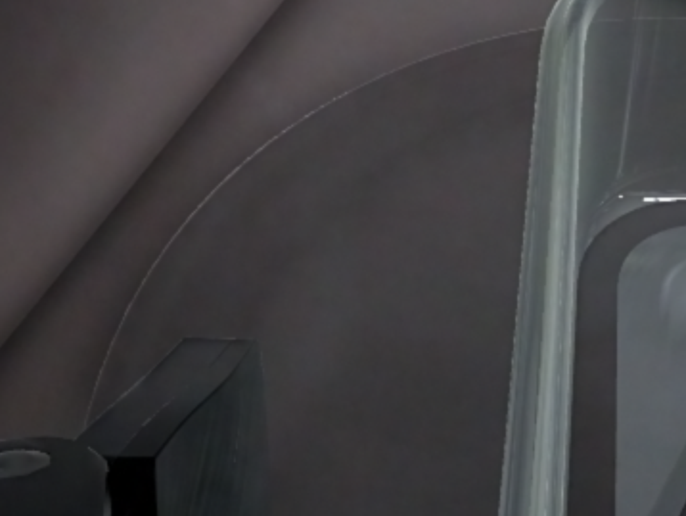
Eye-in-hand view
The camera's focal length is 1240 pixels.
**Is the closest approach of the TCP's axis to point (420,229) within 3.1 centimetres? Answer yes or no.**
yes

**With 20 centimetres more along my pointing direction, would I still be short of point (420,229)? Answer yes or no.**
no

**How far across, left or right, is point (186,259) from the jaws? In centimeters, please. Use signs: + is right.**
-6.0

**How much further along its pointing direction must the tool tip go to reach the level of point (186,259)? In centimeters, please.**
10.7

